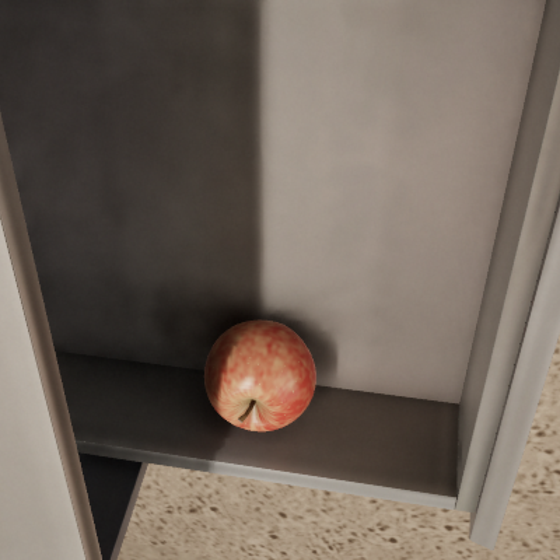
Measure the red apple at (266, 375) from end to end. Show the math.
Real span ~ 7.9 cm
Endpoints: (204, 375), (316, 375)
Apparent span = 316 - 204 = 112 px
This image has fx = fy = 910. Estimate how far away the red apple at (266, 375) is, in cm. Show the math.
Distance from the camera = focal length * real span / apparent span = 910 * 7.9 / 112 = 64.2 cm
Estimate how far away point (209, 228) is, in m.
0.628
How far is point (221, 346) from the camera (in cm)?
64.3
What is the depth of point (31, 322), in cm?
38.9
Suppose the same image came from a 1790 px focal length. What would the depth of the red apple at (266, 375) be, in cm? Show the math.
Distance from the camera = focal length * real span / apparent span = 1790 * 7.9 / 112 = 126.3 cm
